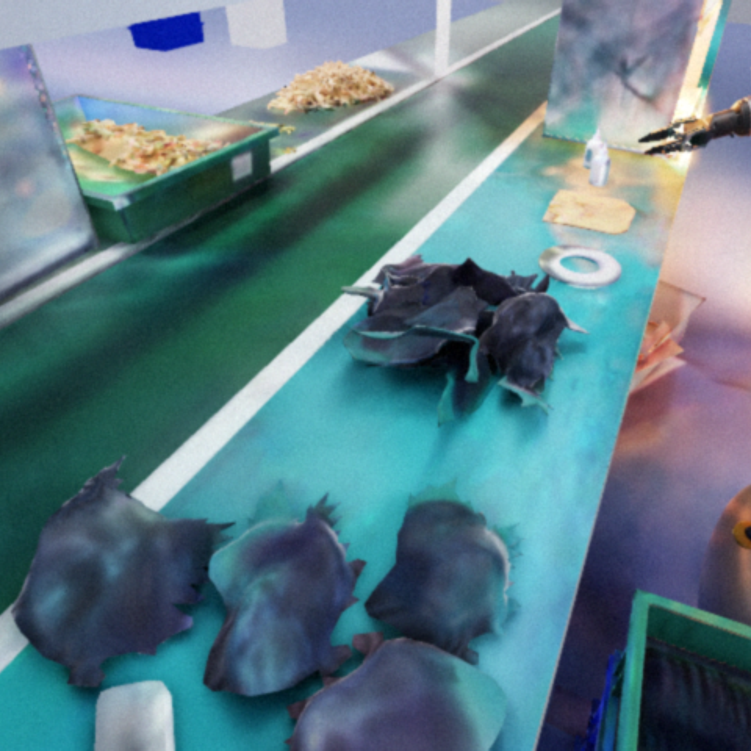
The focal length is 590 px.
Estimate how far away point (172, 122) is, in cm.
132.0
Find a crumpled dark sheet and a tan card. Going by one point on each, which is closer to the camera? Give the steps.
Crumpled dark sheet: at (535, 399), depth ≈ 68.8 cm
Tan card: at (601, 212), depth ≈ 117.6 cm
Comparison: 68.8 < 117.6
Answer: crumpled dark sheet
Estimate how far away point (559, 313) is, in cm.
77.6
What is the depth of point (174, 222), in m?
1.088
